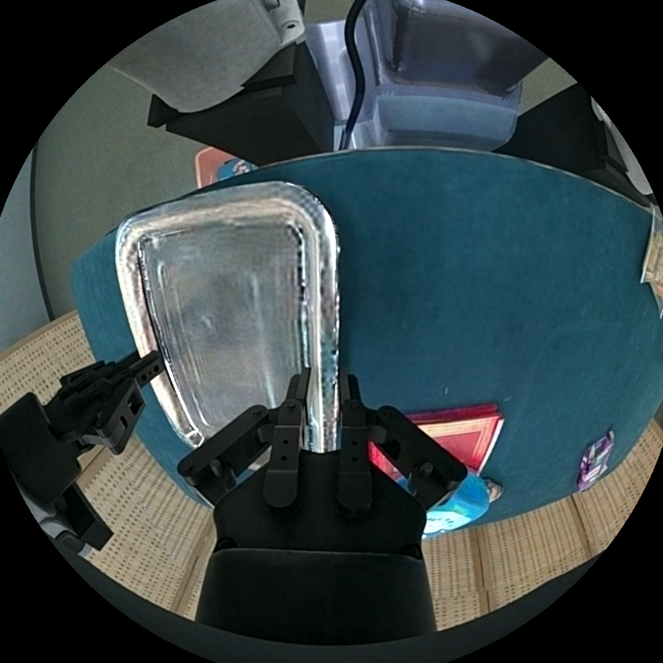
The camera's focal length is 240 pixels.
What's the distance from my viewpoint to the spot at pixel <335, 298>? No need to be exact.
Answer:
Roughly 13 cm.
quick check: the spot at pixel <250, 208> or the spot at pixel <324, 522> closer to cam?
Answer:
The nearer one is the spot at pixel <324, 522>.
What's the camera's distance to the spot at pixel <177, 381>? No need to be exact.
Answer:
Looks like 21 cm.
